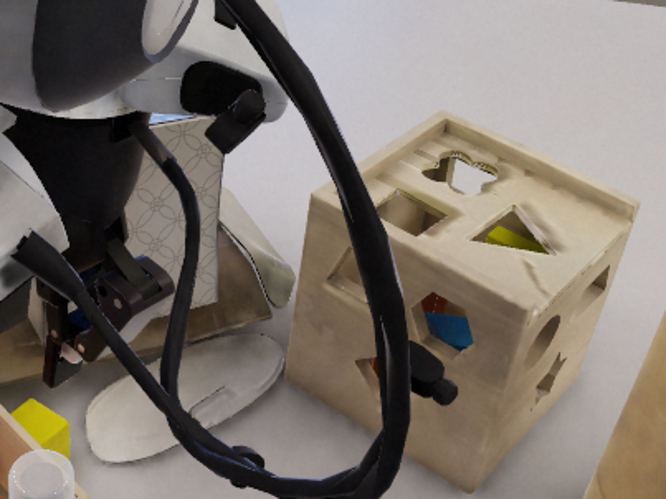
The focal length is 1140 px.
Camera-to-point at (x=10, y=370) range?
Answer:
~25.0 in
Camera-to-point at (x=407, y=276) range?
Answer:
~24.1 in
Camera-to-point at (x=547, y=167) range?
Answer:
~27.0 in
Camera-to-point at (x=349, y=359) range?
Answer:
~26.3 in
